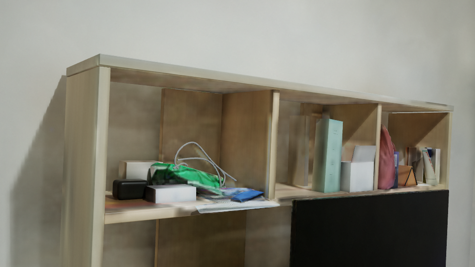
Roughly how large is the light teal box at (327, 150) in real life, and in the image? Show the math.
True span ≈ 19.5 cm
Edges: (325, 192), (329, 118)
Span in the image = sqrt((329 - 325)^2 + (192 - 118)^2) = 74 px
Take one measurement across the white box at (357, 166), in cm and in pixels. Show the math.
True span ≈ 12.8 cm
Edges: (356, 191), (359, 145)
Span in the image = sqrt((359 - 356)^2 + (191 - 145)^2) = 46 px
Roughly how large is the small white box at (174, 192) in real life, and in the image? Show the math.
True span ≈ 10.5 cm
Edges: (145, 194), (196, 192)
Span in the image = sqrt((196 - 145)^2 + (194 - 192)^2) = 51 px
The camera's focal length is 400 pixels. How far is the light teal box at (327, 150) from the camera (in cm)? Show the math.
Depth = focal length * true span / span in the image = 400 * 19.5 / 74 = 105.4 cm
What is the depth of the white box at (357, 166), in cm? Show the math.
Depth = focal length * true span / span in the image = 400 * 12.8 / 46 = 111.3 cm
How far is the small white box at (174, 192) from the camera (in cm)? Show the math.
Depth = focal length * true span / span in the image = 400 * 10.5 / 51 = 82.4 cm
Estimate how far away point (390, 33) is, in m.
1.55
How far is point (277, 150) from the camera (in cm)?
123.2
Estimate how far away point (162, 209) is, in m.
0.74
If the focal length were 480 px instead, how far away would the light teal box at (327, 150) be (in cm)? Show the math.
Depth = focal length * true span / span in the image = 480 * 19.5 / 74 = 126.5 cm
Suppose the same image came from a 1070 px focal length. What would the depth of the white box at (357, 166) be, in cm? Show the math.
Depth = focal length * true span / span in the image = 1070 * 12.8 / 46 = 297.7 cm
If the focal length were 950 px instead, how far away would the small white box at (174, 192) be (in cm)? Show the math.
Depth = focal length * true span / span in the image = 950 * 10.5 / 51 = 195.6 cm
